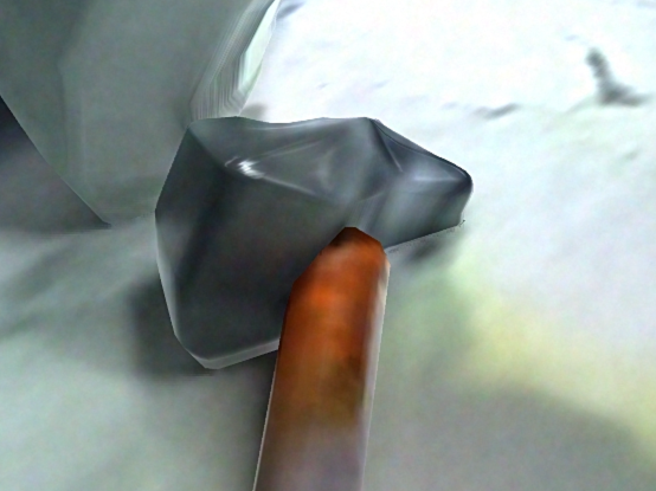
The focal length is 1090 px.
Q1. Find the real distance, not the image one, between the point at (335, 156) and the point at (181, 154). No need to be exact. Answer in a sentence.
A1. They're about 6 centimeters apart.

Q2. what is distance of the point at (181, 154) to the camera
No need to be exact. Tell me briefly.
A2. Around 41 centimeters.

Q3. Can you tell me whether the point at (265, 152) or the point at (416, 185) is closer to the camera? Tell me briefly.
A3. Should be the point at (265, 152).

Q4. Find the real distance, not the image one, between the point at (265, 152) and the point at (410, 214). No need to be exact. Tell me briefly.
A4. 9 centimeters or so.

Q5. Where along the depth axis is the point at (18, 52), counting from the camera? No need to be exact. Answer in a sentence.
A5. The camera is 46 centimeters from the point at (18, 52).

